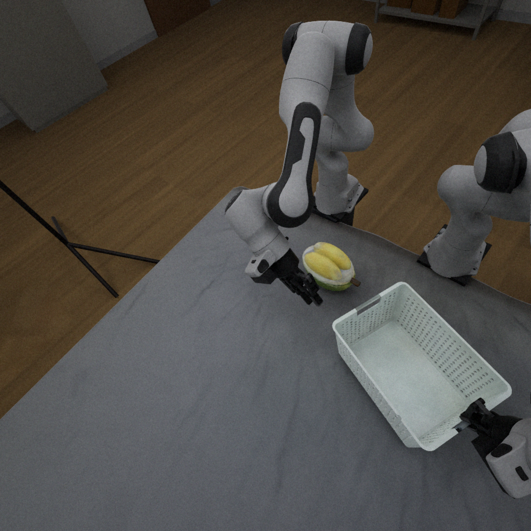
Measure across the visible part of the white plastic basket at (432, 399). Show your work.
Physical size: about 28.0 cm
Edges: (369, 396), (457, 332)
Size in the image = sqrt((457 - 369)^2 + (396 - 332)^2) = 109 px
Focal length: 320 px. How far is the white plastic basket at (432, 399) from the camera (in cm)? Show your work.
Distance from the camera = focal length * physical size / size in the image = 320 * 28.0 / 109 = 82.2 cm
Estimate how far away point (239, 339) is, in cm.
110.4
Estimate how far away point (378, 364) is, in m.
0.985
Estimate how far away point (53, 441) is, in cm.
102.9
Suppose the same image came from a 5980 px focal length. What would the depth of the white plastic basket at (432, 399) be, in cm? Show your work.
Distance from the camera = focal length * physical size / size in the image = 5980 * 28.0 / 109 = 1536.1 cm
